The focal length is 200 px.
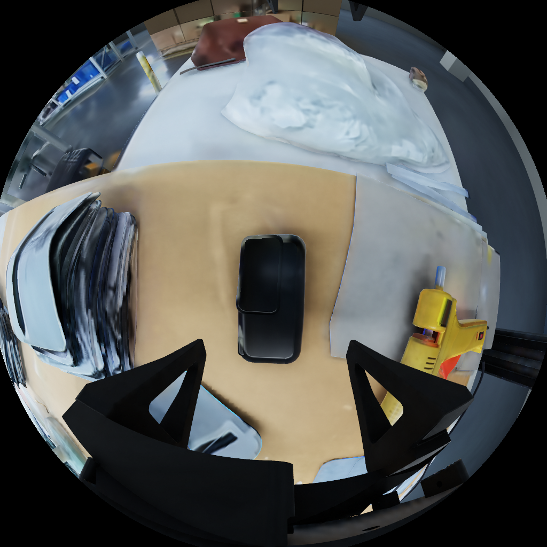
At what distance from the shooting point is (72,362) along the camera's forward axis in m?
0.10

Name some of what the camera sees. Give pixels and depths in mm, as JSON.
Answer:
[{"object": "yellow hot glue gun", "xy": [434, 339], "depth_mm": 137}, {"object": "black case", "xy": [275, 272], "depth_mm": 153}]

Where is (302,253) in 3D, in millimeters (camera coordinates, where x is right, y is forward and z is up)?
(23, 155, 16)

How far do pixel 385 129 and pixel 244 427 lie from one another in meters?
0.43

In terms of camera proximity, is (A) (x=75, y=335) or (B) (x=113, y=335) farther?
(B) (x=113, y=335)

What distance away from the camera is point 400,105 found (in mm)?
219

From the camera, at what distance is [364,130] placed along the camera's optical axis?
19.8 cm

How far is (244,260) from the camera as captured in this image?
154 millimetres

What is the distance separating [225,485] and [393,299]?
8.06 inches

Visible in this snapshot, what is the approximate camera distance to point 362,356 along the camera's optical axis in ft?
0.29

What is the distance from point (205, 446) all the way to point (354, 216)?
0.29 m

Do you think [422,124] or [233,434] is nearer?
[233,434]

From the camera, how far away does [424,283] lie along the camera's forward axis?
0.17 m

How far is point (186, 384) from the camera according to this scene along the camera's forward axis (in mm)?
88

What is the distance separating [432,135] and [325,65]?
10.24 inches

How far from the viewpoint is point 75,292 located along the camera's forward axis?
0.11 meters

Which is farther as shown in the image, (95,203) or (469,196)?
(469,196)

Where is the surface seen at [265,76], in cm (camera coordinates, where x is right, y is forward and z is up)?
(-1.4, 20.3, 32.4)
